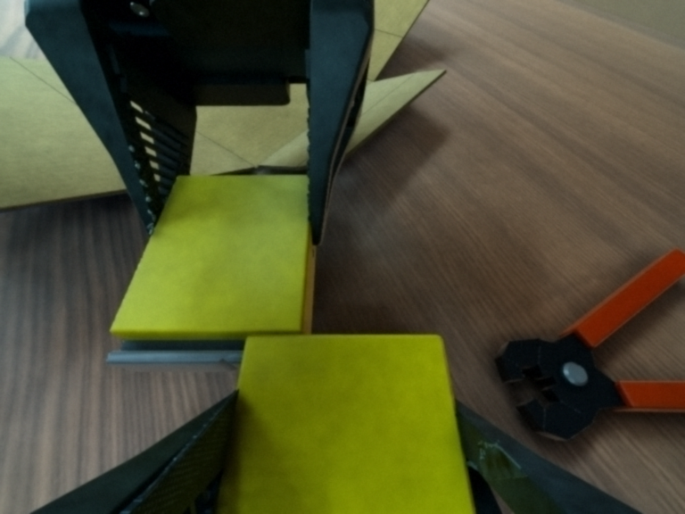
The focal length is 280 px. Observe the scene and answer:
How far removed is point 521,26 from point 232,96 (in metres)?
0.380

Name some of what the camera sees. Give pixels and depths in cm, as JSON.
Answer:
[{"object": "yellow block", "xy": [196, 273], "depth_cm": 9.9}, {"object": "crimper", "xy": [550, 360], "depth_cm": 12.0}]

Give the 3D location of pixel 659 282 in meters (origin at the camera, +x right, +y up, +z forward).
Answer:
(0.153, -0.012, 0.135)

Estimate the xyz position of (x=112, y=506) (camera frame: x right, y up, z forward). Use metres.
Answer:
(-0.033, -0.036, 0.040)

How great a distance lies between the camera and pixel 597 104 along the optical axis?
242mm

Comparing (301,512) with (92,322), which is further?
(92,322)

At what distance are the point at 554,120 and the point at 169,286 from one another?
297 millimetres

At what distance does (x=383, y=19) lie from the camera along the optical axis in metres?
0.274

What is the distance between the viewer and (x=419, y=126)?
0.229m

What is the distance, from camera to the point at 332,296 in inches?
5.89

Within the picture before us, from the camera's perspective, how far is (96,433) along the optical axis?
0.118 m

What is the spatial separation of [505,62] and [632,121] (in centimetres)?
12.6

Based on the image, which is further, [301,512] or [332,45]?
[332,45]

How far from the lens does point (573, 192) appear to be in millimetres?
187

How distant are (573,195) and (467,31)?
0.860ft

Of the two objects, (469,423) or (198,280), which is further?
(198,280)

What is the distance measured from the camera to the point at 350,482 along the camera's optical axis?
6.8 cm

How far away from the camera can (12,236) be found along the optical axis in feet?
0.574
